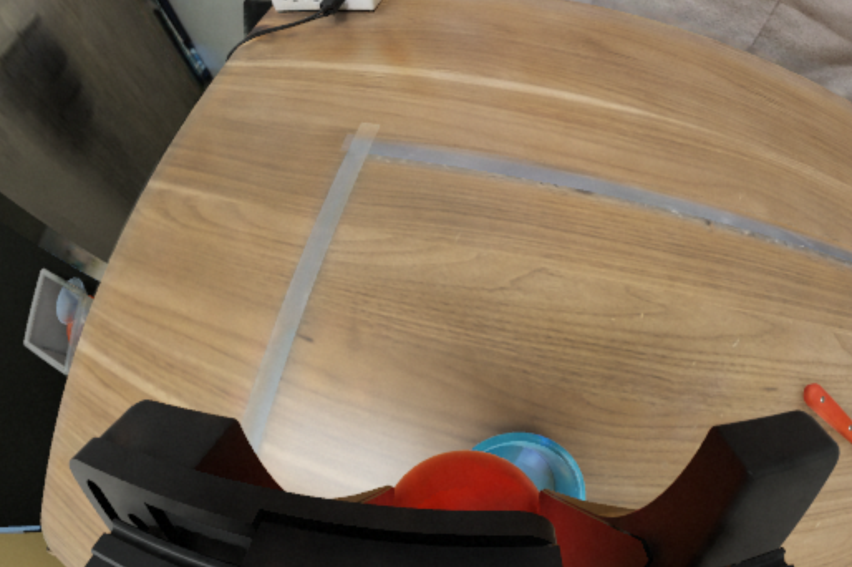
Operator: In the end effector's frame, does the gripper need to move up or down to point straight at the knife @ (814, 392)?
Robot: Down
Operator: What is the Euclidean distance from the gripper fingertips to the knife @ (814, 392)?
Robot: About 28.9 centimeters
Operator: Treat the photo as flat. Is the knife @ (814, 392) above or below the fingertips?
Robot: Above
